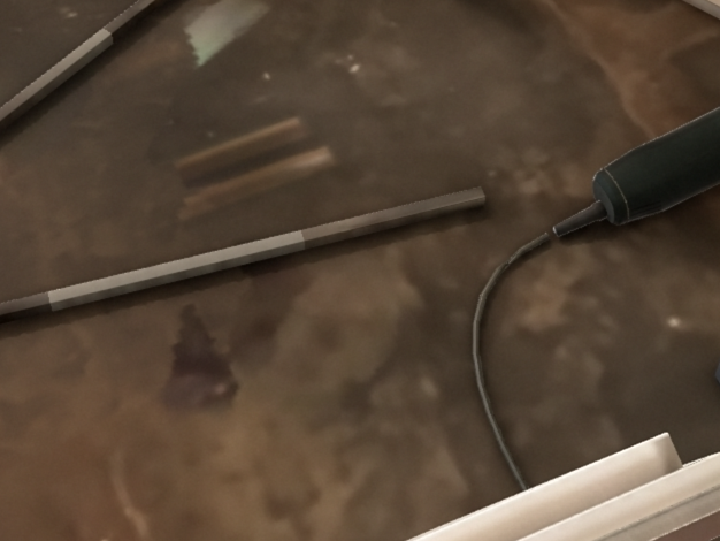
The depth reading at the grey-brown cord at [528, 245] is 1.42 m.
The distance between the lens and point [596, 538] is 0.70 m.
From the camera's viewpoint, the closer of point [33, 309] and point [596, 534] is point [596, 534].
